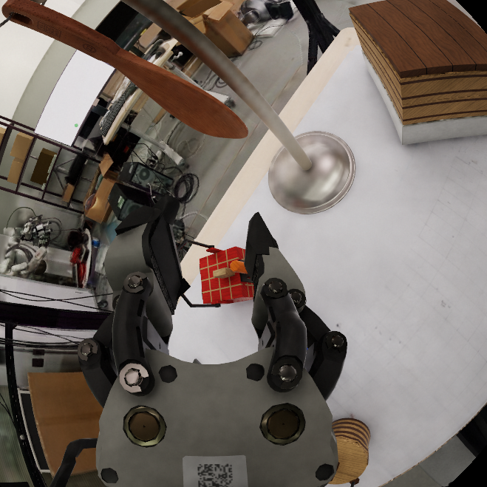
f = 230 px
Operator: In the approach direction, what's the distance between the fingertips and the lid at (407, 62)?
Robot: 118 mm.
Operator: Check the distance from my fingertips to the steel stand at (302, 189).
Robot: 239 mm.
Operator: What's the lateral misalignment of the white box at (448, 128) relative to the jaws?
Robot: Right: 309 mm.
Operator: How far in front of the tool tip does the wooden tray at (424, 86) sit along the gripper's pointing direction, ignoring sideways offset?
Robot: 108 mm.
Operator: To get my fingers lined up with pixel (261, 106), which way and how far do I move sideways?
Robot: Right: 51 mm.
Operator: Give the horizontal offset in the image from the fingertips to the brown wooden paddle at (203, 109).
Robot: Left: 7 mm.
